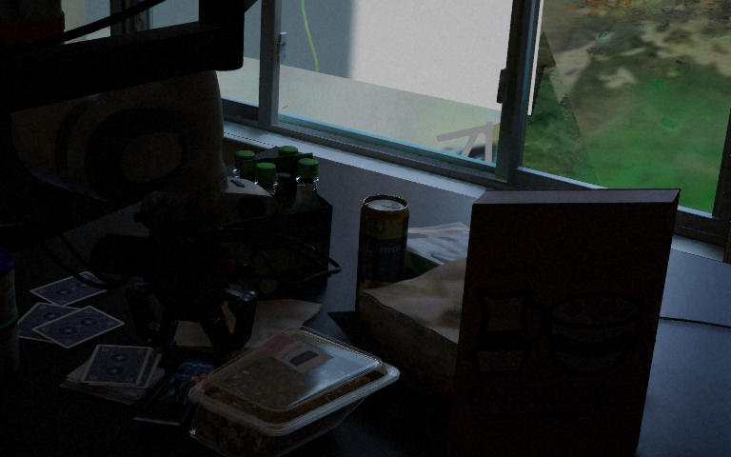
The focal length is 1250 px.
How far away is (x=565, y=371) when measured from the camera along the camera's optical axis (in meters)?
1.193

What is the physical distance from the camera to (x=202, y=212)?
1229mm

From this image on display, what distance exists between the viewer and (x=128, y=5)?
306.5 centimetres

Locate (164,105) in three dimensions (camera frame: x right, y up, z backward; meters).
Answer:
(-0.189, 0.115, -1.170)

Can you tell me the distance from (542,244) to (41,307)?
659 mm

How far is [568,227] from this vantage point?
113.7 cm

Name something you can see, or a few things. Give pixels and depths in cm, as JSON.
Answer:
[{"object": "cereal box", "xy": [540, 304], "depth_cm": 116.1}, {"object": "clear plastic snack box", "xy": [319, 395], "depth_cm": 119.2}]

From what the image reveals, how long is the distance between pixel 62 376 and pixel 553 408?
0.529 m

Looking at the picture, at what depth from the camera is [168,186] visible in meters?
1.213

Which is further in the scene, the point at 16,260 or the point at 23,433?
the point at 16,260

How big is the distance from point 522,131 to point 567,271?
1.479 m

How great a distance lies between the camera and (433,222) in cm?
182.5

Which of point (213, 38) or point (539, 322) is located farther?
point (539, 322)

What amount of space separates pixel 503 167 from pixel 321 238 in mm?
1149

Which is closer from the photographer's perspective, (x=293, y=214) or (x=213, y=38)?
(x=213, y=38)

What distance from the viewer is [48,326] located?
1.447 metres

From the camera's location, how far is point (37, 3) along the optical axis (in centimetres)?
115.2

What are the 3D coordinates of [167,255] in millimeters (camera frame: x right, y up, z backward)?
(-187, -26, -1183)
